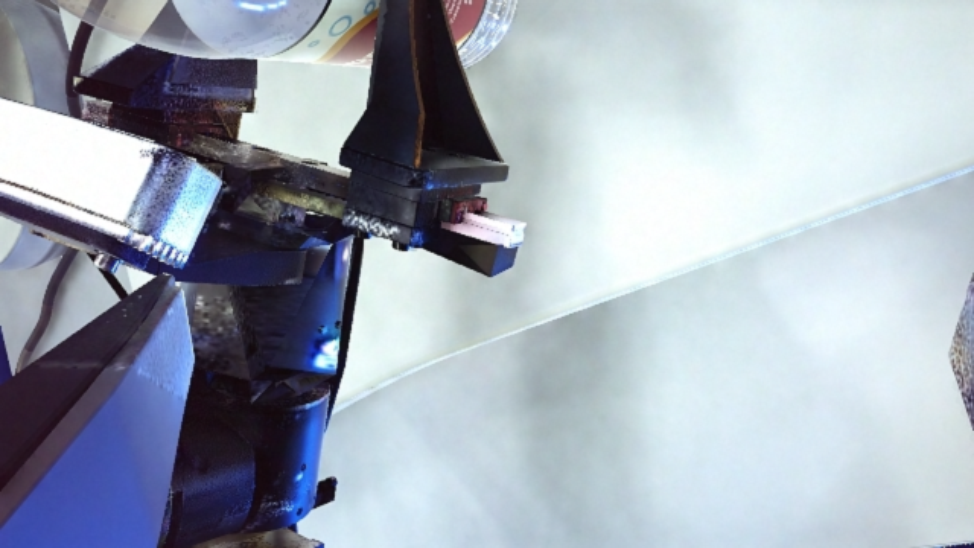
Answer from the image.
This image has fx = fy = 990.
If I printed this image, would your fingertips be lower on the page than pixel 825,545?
No
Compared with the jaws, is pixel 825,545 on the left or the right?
Right
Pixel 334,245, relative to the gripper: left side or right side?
Left
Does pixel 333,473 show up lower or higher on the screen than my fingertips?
Lower
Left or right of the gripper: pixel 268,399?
Left
